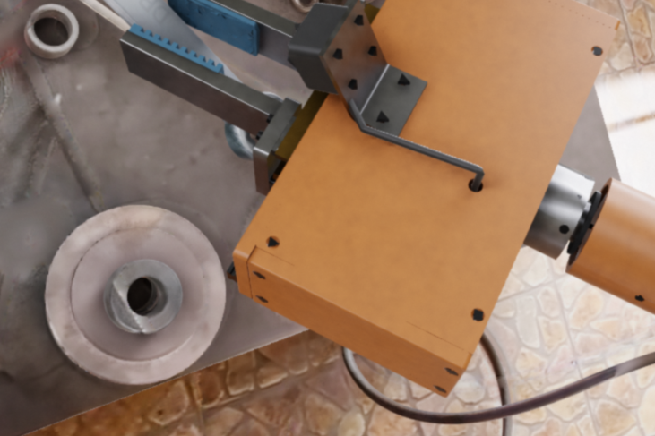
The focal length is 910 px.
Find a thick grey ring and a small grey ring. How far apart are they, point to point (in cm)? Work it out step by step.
Thick grey ring: pixel (121, 285), depth ≈ 52.1 cm
Small grey ring: pixel (42, 52), depth ≈ 56.1 cm
Gap in the image plane ≈ 15.1 cm
Depth gap = 56.1 - 52.1 = 4.0 cm
Straight-line distance = √(gap in the image plane² + depth gap²) = √(15.1² + 4.0²) = 15.6 cm
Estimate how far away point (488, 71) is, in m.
0.34
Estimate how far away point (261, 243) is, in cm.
30.7
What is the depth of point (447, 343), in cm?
29.7
